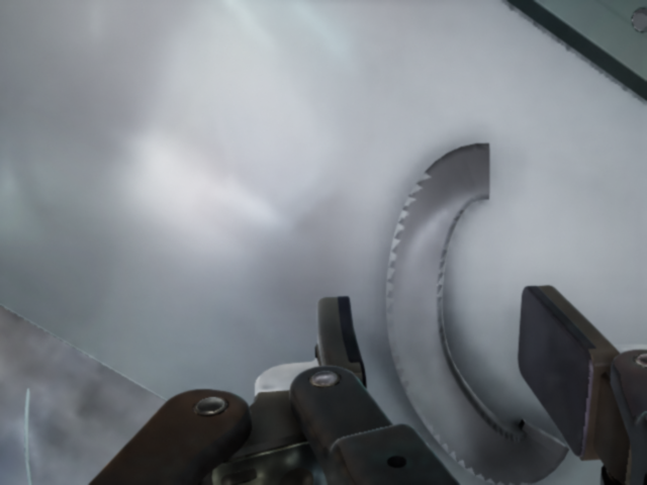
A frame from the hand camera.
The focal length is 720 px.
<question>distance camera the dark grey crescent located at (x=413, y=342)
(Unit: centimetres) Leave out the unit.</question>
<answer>19.6</answer>
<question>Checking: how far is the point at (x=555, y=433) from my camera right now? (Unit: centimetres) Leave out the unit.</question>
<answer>21.2</answer>
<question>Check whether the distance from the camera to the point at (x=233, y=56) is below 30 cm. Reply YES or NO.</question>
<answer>YES</answer>
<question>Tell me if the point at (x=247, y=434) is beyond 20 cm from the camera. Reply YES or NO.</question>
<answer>NO</answer>
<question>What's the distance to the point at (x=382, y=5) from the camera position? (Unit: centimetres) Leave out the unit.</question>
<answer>19.8</answer>
